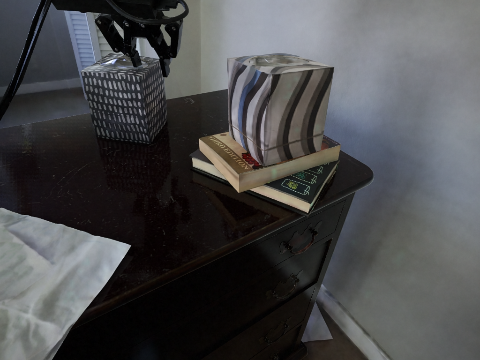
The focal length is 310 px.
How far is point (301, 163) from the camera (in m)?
0.488
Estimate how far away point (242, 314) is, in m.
0.584
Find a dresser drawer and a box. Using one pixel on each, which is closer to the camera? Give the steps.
Dresser drawer: pixel (280, 325), depth ≈ 72.5 cm
Box: pixel (119, 108), depth ≈ 55.2 cm
Compare the depths: 55.2 < 72.5
Closer: box
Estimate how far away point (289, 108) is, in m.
0.415
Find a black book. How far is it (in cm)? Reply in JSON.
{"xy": [304, 191], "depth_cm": 45.3}
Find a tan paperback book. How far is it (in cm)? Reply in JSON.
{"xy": [223, 156], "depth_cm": 46.4}
